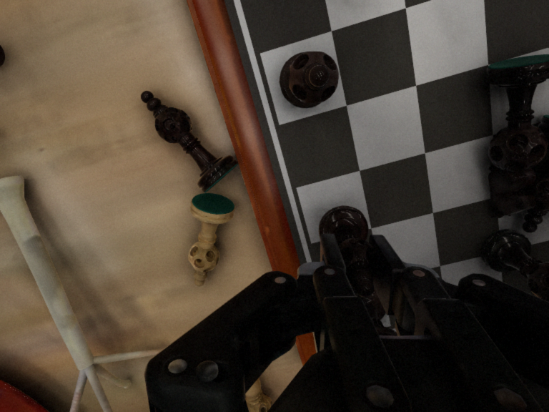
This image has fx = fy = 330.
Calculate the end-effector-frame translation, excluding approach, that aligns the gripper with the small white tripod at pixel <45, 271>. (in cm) 19.2 cm to the left, 3.6 cm down
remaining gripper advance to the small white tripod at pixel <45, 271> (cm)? 3.5 cm
